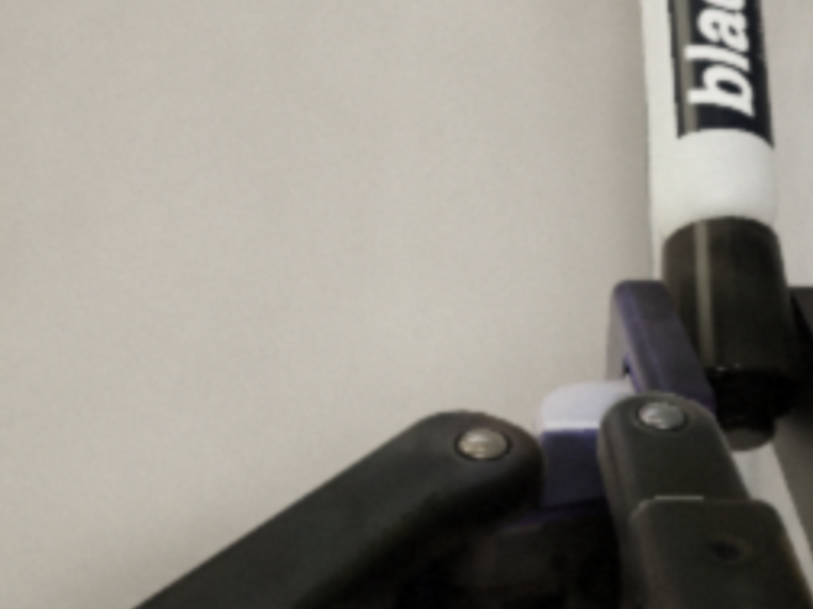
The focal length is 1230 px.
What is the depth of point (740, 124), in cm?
16.4
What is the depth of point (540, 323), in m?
0.187
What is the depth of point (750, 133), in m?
0.164
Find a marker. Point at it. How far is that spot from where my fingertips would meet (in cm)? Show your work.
Where the fingertips would meet: at (716, 346), depth ~ 16.9 cm
Marker: at (701, 17), depth ~ 17.2 cm
Ahead = object depth - fingertip depth = 17.2 - 16.9 = 0.3 cm
Right of the fingertips ~ -0.1 cm
Down from the fingertips ~ -4.6 cm
Distance = sqrt(ahead**2 + right**2 + down**2) = sqrt(0.3**2 + (-0.1)**2 + (-4.6)**2) = 4.6 cm
